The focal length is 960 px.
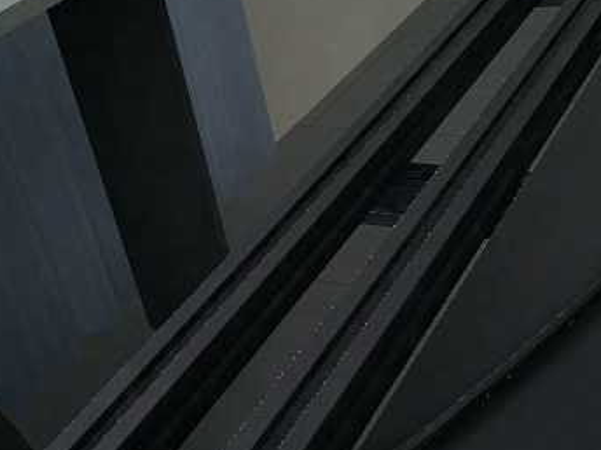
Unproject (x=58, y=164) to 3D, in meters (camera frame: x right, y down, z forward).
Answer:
(-0.410, -0.102, 1.610)

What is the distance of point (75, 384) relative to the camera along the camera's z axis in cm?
168.3

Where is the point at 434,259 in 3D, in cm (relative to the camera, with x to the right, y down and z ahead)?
(6.2, 1.6, 44.9)

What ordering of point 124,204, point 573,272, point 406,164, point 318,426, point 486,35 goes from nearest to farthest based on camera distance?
point 318,426 → point 573,272 → point 406,164 → point 486,35 → point 124,204

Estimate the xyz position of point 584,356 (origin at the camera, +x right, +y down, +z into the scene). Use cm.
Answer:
(11.9, 5.6, 41.0)

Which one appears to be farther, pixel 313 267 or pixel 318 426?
pixel 313 267

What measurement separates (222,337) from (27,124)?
121.6cm

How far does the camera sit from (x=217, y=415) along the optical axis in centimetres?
154.7

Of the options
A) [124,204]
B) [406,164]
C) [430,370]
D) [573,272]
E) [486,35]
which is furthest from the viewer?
[124,204]

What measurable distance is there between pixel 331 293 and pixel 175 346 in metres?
1.359

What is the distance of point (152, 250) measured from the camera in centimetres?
165.9

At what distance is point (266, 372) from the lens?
1.622 m

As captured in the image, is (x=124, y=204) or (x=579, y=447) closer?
(x=579, y=447)

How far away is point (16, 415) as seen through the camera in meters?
1.635

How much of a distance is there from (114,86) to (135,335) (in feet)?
1.687

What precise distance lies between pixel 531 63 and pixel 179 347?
0.311m

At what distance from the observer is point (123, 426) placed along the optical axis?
15.14 inches

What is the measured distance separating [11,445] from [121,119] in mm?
1298

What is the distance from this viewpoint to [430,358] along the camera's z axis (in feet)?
1.396

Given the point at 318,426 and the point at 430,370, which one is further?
the point at 430,370

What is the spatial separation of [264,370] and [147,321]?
30.2 cm

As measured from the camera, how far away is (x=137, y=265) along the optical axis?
5.593 feet

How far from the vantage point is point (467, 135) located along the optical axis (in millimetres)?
547
